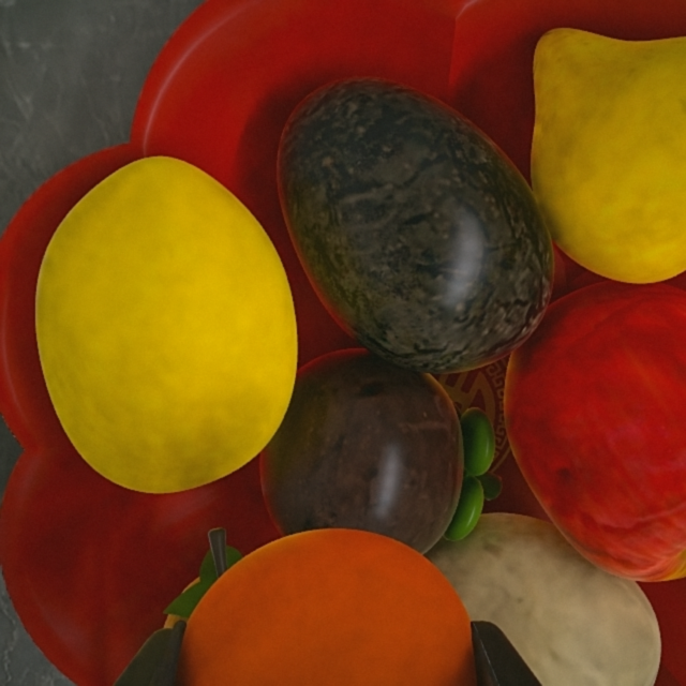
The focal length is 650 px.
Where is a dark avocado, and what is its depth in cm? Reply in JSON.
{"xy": [467, 249], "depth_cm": 14.2}
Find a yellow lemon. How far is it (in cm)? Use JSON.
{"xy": [146, 384], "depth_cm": 13.3}
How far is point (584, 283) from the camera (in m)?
0.206
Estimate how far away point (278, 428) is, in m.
0.171
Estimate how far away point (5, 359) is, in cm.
17.3
